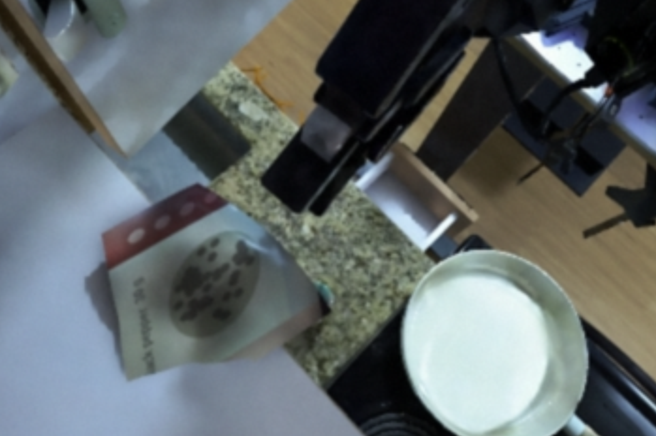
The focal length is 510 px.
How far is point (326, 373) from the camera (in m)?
0.845
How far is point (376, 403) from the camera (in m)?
0.784
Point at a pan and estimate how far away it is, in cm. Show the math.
Location: (482, 348)
Edge pixels: (447, 428), (588, 364)
Span in the image = sqrt((588 - 447)**2 + (428 - 364)**2) = 155 px
Real span ~ 23.6 cm
Depth = focal length * real span / span in the image = 510 * 23.6 / 155 = 77.7 cm
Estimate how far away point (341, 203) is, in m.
0.946
